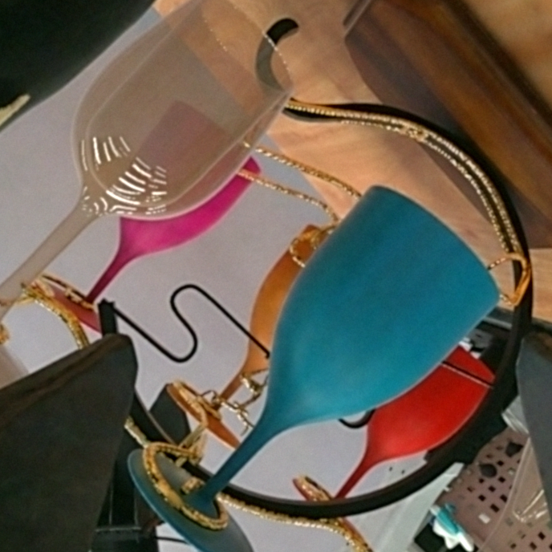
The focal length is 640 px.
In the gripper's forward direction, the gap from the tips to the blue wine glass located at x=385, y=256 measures 3.8 inches.
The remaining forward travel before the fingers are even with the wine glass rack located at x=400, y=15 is 10.2 inches.
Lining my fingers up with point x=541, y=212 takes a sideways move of 5.2 inches to the right.
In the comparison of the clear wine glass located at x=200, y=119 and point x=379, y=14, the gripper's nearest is the clear wine glass located at x=200, y=119.
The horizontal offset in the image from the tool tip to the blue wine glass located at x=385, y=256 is 0.9 inches to the right.
